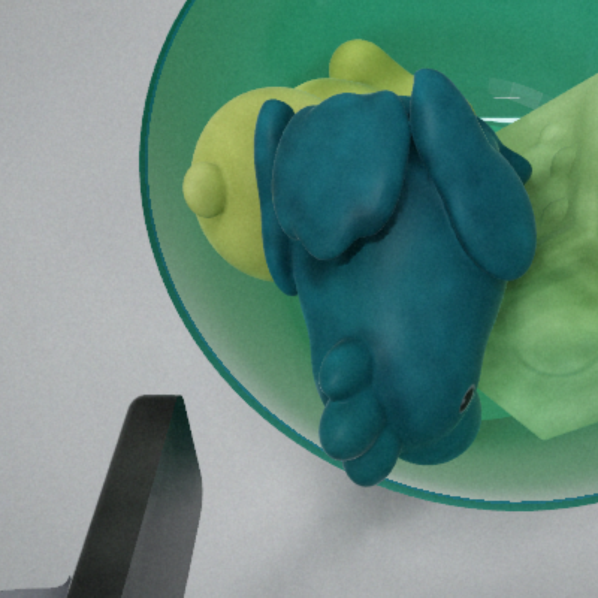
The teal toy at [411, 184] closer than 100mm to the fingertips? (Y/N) Y
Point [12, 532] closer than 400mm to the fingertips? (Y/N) Y
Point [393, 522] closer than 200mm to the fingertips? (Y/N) Y
